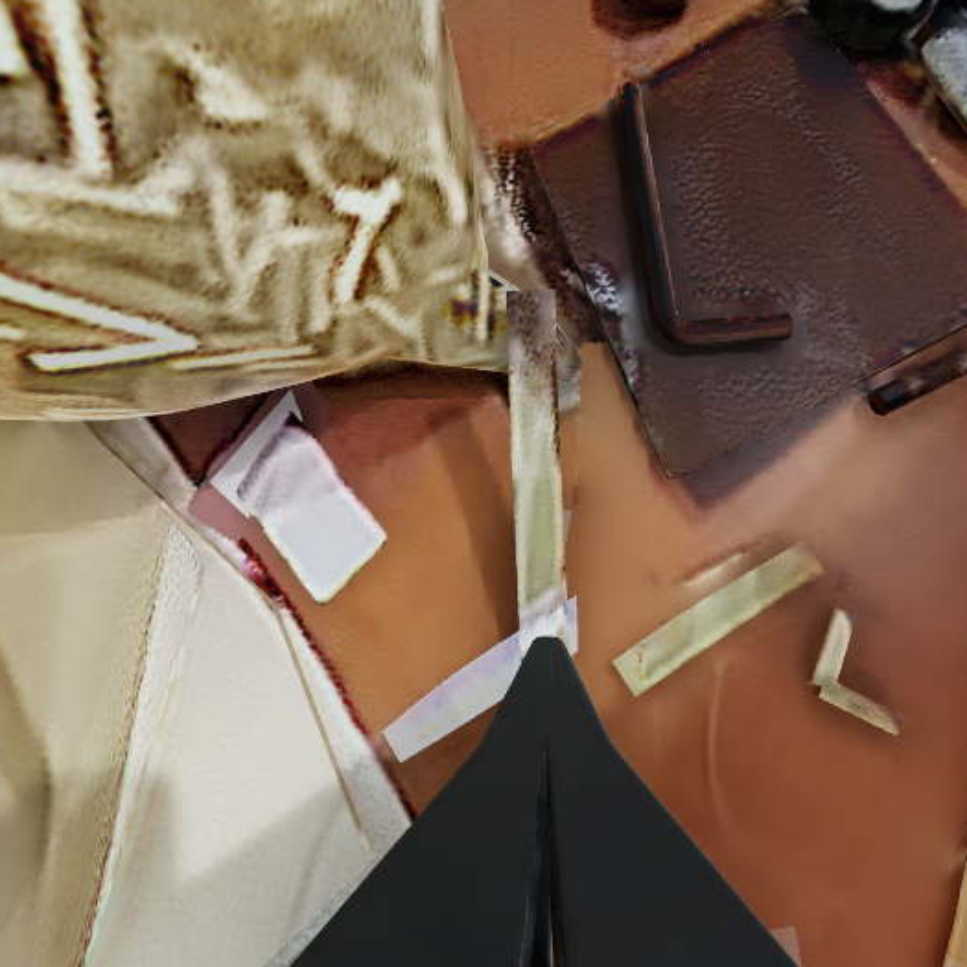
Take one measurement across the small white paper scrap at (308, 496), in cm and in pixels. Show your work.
Actual size ~ 2.0 cm
Edges: (265, 535), (338, 471)
Size in pixels = sqrt((338 - 265)**2 + (535 - 471)**2) = 97 px
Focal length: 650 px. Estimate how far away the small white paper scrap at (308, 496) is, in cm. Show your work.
Distance from the camera = focal length * actual size / size in pixels = 650 * 2.0 / 97 = 13.4 cm
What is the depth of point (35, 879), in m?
0.121
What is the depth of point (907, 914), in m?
0.122
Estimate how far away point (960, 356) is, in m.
0.141
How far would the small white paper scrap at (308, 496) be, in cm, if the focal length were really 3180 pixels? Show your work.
Distance from the camera = focal length * actual size / size in pixels = 3180 * 2.0 / 97 = 65.6 cm
